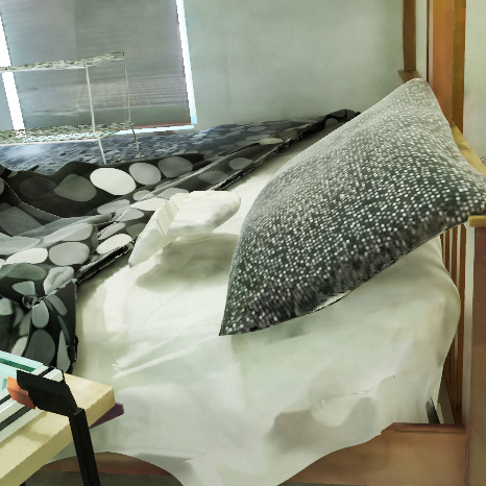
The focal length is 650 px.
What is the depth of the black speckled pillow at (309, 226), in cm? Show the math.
Real size ≈ 40.7 cm
Edge pixels: (229, 272), (456, 145)
Size in pixels = √((456 - 229)² + (272 - 145)²) = 260 px
Depth = focal length · real size / size in pixels = 650 · 40.7 / 260 = 101.8 cm
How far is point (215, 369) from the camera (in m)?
1.068
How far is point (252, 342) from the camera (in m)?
1.055
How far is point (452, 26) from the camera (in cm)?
128.5
